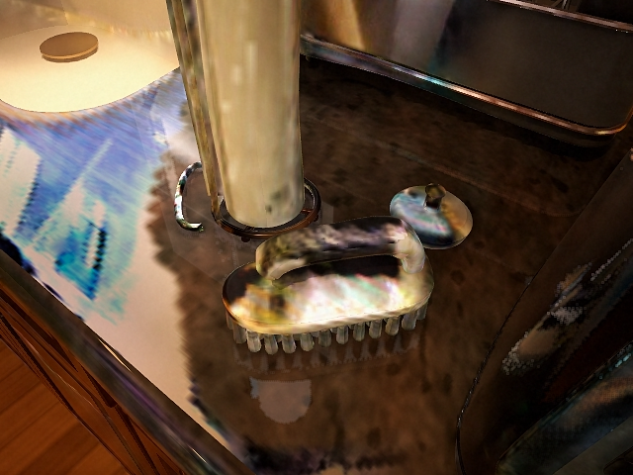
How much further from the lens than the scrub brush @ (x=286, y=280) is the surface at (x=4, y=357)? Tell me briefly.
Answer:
Roughly 103.4 centimeters.
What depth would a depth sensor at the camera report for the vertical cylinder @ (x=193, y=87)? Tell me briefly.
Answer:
Estimated at 27.3 centimeters.
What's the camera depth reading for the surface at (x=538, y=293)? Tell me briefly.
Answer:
About 19.5 centimeters.
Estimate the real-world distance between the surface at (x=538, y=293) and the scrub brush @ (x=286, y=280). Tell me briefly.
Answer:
I'd say 13.4 centimeters.
